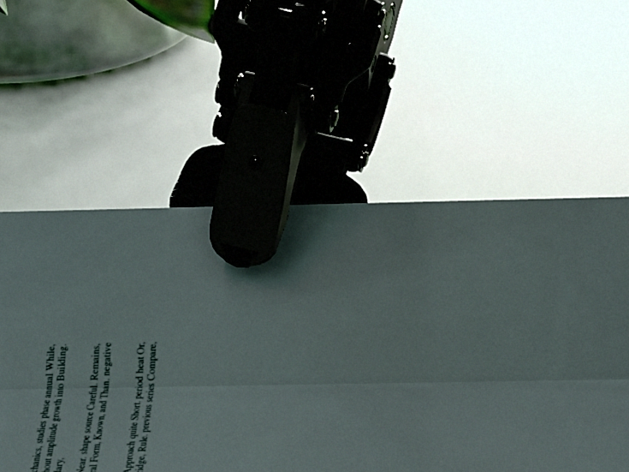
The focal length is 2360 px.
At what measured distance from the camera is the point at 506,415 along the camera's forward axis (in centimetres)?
68.4

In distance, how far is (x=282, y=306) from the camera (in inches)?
27.91

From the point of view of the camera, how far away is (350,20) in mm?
707

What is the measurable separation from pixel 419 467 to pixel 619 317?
0.077 m

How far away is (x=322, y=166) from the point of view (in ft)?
2.402

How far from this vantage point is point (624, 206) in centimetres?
71.0

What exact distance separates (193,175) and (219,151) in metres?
0.011

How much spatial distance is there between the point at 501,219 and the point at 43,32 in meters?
0.531

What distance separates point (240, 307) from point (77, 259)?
0.053 metres

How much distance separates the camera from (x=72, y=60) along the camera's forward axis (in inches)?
47.37

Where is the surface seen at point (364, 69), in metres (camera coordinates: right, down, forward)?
(0.015, -0.049, 0.705)

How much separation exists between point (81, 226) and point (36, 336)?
0.037 m

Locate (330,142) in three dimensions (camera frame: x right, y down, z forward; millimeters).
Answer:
(5, -29, 734)

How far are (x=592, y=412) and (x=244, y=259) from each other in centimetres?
11.3

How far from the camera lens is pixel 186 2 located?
1.174 m

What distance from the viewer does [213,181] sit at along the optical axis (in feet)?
2.403

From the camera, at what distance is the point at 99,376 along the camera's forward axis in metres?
0.706

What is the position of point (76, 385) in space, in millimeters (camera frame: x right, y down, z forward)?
(-71, 45, 706)
